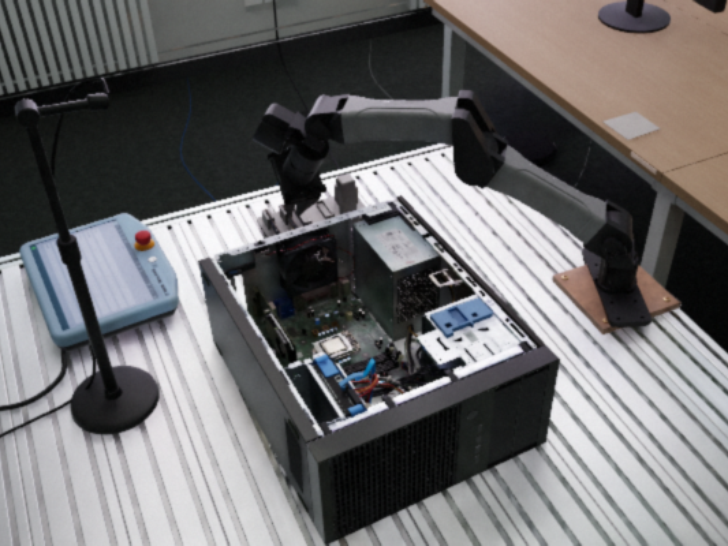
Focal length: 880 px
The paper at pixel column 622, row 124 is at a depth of 2.06 metres.
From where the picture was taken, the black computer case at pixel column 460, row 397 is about 1.12 metres away.
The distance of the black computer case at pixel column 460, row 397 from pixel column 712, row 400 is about 0.46 metres.
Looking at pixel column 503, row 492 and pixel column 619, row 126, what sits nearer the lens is pixel column 503, row 492.
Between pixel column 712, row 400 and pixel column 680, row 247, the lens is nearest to pixel column 712, row 400.
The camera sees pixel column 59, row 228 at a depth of 1.14 metres.
